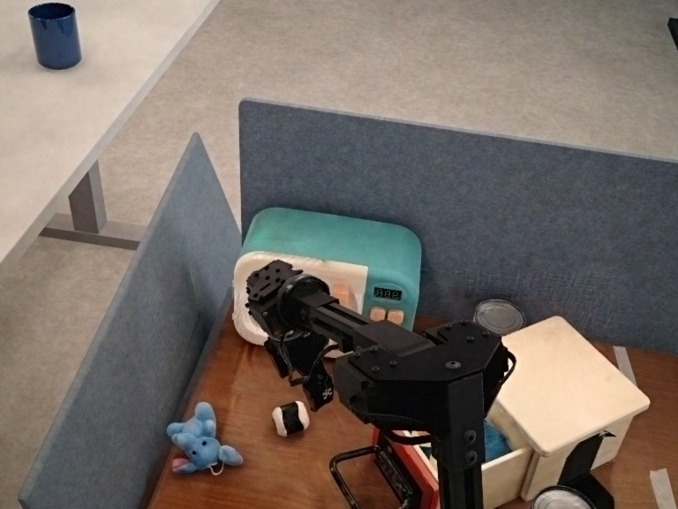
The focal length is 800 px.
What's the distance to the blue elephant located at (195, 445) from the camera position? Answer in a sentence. Seen from the camera, the blue elephant located at (195, 445) lies at a depth of 84.5 cm.
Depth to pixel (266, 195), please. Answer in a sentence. Seen from the camera, pixel (266, 195) lies at a depth of 99.6 cm.
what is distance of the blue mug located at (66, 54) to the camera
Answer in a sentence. The camera's distance to the blue mug located at (66, 54) comes out to 141.8 cm.
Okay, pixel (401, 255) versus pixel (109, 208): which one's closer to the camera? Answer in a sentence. Of pixel (401, 255) and pixel (109, 208), the camera is closer to pixel (401, 255).
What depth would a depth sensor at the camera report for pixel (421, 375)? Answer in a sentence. Measured from the camera, pixel (421, 375) is 45.8 cm away.
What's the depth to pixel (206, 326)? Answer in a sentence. Pixel (206, 326) has a depth from the camera of 107.0 cm.
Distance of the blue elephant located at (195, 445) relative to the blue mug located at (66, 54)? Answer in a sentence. The blue mug located at (66, 54) and the blue elephant located at (195, 445) are 86.7 cm apart.
